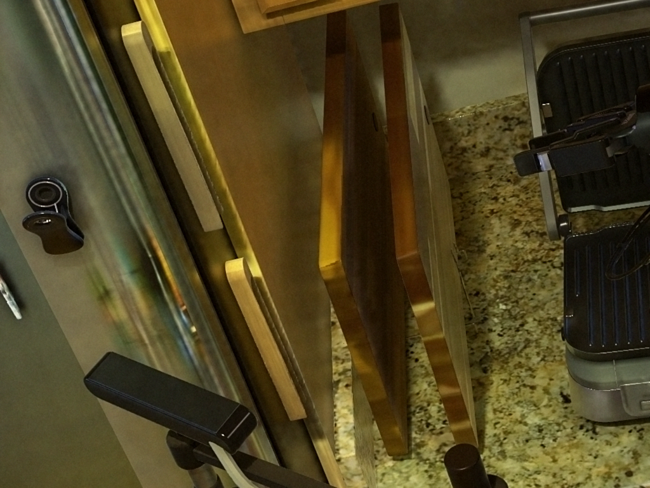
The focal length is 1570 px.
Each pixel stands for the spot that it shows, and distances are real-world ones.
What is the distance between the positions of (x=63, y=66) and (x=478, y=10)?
0.98m

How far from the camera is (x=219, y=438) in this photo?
1.21m

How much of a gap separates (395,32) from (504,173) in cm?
35.0

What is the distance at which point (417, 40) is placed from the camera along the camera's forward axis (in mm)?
2101

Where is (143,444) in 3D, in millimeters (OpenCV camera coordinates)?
(-168, 185, 1451)

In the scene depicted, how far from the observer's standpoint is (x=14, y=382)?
4.581 feet

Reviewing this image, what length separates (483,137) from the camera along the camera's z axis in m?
2.18

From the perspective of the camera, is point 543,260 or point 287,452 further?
point 543,260

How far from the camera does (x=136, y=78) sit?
52.03 inches

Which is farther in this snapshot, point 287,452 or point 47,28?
point 287,452

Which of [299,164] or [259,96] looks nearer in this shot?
[259,96]

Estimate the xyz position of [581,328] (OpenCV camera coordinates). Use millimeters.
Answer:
(293, 96, 1794)

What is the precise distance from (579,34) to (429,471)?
653mm

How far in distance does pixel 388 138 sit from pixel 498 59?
41.0 cm

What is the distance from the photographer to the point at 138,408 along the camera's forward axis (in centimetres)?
127.4

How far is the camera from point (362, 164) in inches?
74.46

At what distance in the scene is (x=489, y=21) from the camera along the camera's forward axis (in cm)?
208.4
